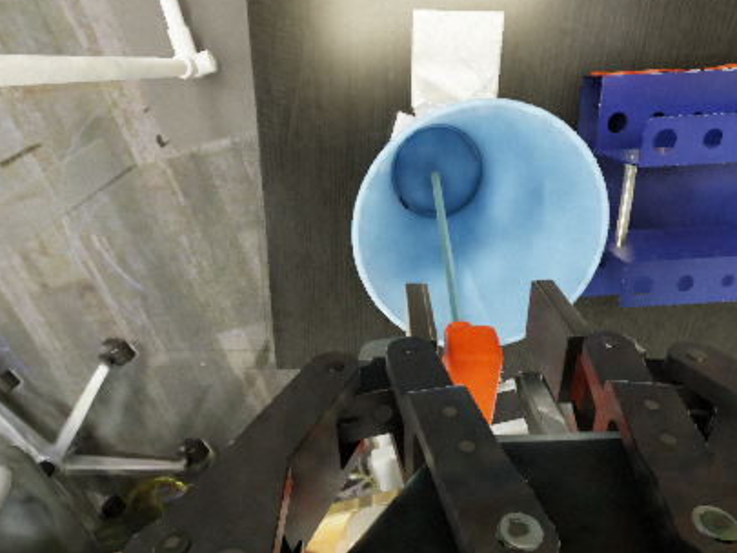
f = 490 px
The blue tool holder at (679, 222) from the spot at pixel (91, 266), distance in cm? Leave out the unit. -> 140
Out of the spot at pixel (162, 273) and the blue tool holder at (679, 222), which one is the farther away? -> spot at pixel (162, 273)
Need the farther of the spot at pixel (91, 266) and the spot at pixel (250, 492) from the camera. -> spot at pixel (91, 266)
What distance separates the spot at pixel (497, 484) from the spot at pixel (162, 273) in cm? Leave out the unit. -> 141
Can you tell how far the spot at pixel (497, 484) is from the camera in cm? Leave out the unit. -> 7
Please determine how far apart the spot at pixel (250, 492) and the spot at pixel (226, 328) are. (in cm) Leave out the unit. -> 139
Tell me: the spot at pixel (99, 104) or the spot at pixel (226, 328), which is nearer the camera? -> spot at pixel (99, 104)
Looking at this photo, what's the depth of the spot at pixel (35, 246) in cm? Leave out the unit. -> 134
